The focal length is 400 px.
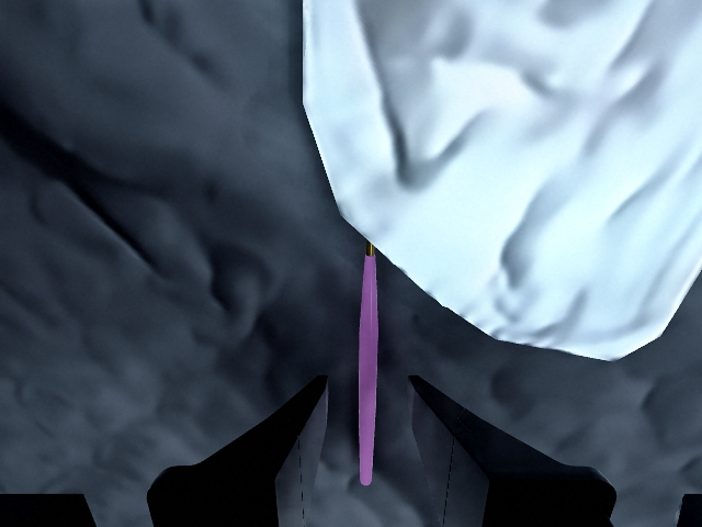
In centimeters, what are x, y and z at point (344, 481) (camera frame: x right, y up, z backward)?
(-0.3, -10.8, -19.6)

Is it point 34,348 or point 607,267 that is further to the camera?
point 34,348

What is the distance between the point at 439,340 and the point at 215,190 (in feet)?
0.354

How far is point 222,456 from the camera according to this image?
0.095 m

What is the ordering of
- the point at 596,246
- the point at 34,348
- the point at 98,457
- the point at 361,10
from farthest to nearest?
the point at 98,457 > the point at 34,348 > the point at 596,246 > the point at 361,10

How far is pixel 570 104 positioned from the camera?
0.380 feet

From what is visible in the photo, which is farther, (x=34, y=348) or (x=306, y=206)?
(x=34, y=348)

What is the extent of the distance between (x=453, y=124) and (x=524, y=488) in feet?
0.331

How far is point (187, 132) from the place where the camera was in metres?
0.136

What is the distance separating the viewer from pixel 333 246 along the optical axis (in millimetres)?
153

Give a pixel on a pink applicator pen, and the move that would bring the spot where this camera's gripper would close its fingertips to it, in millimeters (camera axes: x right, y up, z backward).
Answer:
(368,343), offset (0, 18, 8)

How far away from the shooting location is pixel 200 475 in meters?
0.087

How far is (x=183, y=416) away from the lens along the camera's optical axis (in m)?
0.184

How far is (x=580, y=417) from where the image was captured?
0.179 metres

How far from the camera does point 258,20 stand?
125 millimetres

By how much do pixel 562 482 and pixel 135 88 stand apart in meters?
0.163

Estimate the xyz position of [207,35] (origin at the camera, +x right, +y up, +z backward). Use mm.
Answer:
(-46, 72, -126)

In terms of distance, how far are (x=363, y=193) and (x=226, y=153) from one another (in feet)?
0.167
